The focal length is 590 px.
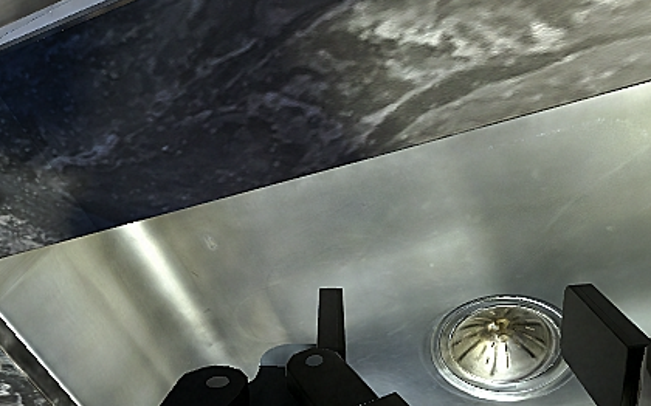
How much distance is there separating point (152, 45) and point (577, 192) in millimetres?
291

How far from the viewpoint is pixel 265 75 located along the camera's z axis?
23.1cm

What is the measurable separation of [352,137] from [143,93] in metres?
0.087

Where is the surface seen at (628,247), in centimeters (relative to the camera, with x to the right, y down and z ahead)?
(21.4, 3.1, 40.8)

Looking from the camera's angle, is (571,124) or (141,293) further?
(141,293)

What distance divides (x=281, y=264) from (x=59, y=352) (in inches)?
6.67

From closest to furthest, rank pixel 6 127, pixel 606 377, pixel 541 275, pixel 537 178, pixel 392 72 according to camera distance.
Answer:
pixel 606 377
pixel 392 72
pixel 6 127
pixel 537 178
pixel 541 275

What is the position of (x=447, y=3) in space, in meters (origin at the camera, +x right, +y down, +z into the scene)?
(0.042, -0.069, 0.206)

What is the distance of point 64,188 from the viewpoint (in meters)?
0.277

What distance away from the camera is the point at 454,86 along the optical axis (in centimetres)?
22.1

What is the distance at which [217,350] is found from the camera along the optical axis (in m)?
0.527

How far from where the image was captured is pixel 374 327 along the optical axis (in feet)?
1.604

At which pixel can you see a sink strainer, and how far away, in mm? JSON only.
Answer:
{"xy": [520, 352], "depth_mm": 507}

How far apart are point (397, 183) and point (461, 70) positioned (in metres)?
0.197

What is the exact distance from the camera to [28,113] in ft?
0.847

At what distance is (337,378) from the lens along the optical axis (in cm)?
11.0

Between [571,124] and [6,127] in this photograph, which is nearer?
[6,127]

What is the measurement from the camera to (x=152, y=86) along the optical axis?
241mm
